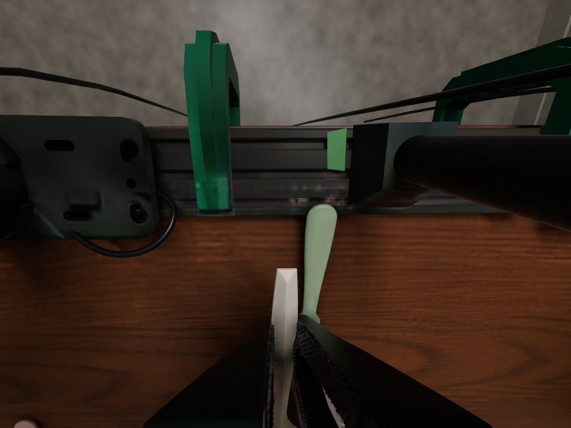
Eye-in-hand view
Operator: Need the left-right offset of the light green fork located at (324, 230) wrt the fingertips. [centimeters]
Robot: right 3.5 centimetres
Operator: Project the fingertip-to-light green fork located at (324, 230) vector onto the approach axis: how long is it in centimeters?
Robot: 7.2 centimetres
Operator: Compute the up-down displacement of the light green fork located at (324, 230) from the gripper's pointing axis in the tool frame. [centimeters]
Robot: up 2.5 centimetres
